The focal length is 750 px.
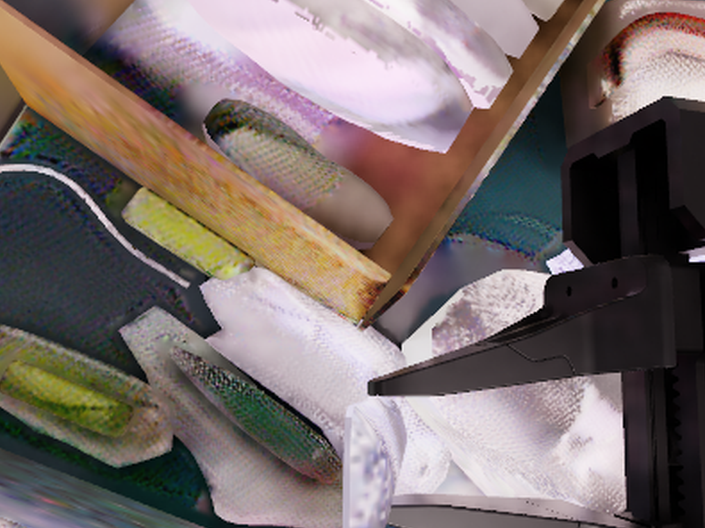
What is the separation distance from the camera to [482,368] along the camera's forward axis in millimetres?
188

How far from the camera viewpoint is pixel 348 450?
113 millimetres

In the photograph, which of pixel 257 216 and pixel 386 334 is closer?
pixel 257 216

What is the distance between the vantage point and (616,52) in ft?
1.16

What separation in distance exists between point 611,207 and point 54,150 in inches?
10.65

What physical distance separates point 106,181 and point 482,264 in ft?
0.64

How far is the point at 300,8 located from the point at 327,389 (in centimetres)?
17.2

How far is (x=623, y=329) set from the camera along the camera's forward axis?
0.19 meters

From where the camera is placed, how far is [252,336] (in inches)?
14.06

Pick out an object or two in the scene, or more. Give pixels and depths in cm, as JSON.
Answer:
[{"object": "white elongated oval slab", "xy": [411, 95], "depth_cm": 33.3}]

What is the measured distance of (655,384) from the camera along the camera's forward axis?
20.6 cm

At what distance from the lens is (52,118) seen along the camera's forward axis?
0.37 m

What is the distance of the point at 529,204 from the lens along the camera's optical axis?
0.41 m

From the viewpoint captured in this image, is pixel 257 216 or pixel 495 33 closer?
pixel 257 216

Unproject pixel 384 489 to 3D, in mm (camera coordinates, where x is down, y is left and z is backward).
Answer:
(35, -5, -118)

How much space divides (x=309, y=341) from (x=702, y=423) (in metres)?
0.20

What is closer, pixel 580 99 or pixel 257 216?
pixel 257 216

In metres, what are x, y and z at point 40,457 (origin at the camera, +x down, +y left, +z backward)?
(0.086, 0.139, -0.351)
